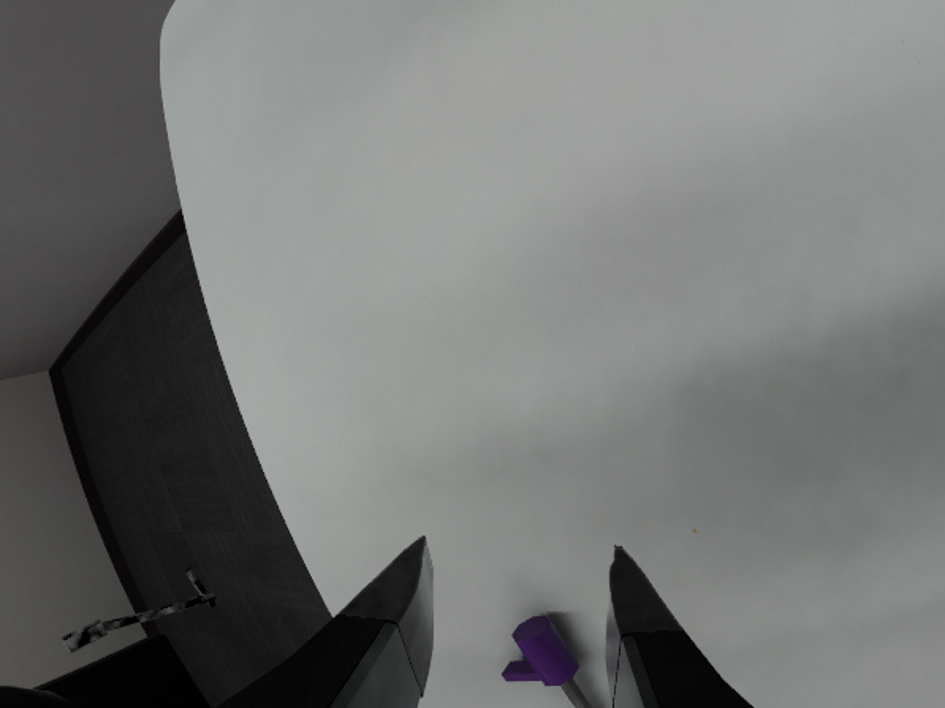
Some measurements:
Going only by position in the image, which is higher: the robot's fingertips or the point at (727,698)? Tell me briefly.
In the image, the robot's fingertips appear higher than the point at (727,698).
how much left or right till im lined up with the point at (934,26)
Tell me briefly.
I'd say 11.3 cm right.
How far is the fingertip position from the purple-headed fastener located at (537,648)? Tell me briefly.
Distance is 11.9 cm.
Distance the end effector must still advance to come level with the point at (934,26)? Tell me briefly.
6.6 cm from the fingertips.
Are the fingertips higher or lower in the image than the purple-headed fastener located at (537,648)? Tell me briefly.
The fingertips are higher in the image.
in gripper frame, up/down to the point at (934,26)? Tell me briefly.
11.3 cm up.
